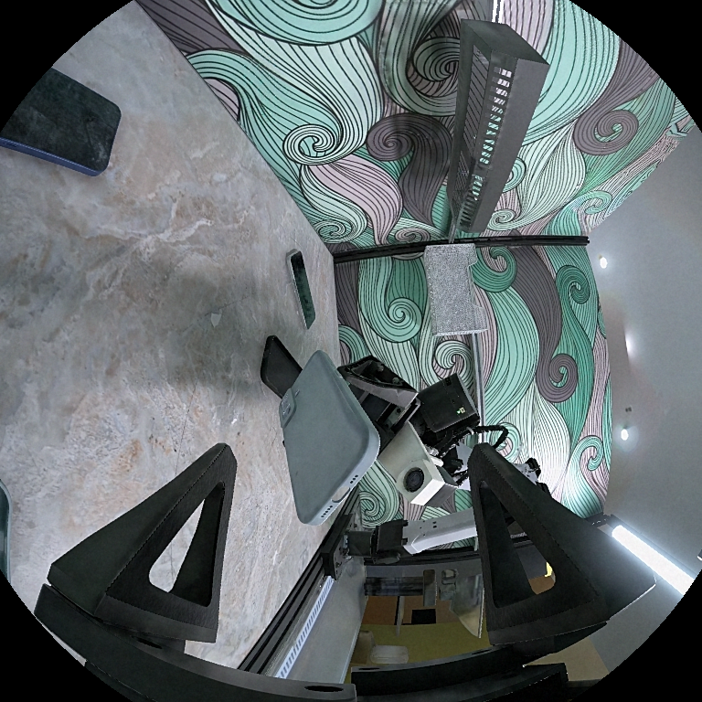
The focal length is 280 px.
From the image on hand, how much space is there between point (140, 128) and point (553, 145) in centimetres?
68.4

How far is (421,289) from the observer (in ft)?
2.830

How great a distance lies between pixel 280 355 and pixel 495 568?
15.37 inches

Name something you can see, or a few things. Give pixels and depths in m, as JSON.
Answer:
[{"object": "phone", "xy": [296, 261], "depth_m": 0.500}]

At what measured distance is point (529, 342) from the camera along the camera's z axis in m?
0.780

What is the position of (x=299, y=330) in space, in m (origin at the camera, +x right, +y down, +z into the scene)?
(-0.095, -0.038, 0.515)

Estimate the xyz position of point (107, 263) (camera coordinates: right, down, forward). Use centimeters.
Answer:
(-17.2, -6.2, 14.2)

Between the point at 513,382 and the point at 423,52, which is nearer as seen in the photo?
the point at 423,52

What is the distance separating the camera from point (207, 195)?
0.257m

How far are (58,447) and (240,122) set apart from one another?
0.496 meters

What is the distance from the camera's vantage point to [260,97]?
29.7 cm

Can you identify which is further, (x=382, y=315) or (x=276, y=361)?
(x=382, y=315)

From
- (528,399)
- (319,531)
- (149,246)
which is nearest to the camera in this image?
(149,246)

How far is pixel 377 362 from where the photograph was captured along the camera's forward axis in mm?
272

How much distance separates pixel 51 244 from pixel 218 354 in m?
0.199

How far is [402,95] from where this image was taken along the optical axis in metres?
0.321

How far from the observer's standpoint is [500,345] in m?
0.800

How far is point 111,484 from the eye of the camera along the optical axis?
127 millimetres
